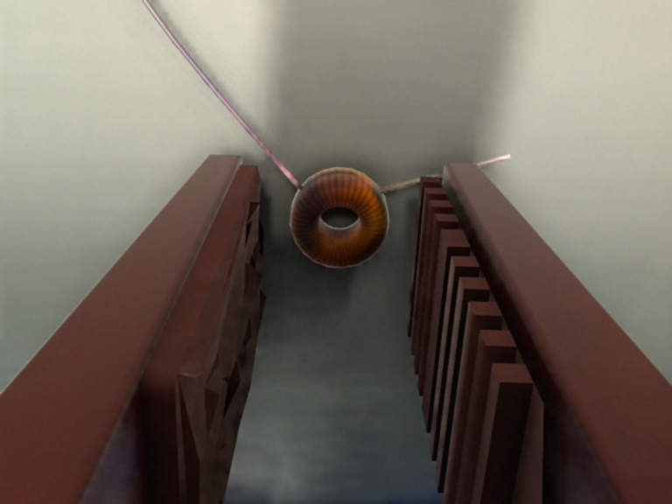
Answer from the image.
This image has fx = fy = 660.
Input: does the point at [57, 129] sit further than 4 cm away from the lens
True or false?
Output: True.
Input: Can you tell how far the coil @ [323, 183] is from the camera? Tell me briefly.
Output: Estimated at 8.0 cm.
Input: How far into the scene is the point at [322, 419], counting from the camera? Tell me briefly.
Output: Somewhere near 10.7 cm.
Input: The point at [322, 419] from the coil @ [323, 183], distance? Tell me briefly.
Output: About 4.5 cm, straight-line.
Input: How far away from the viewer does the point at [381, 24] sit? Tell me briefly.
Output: About 7.6 cm.
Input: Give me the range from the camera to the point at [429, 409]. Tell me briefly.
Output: Depth: 6.4 cm.
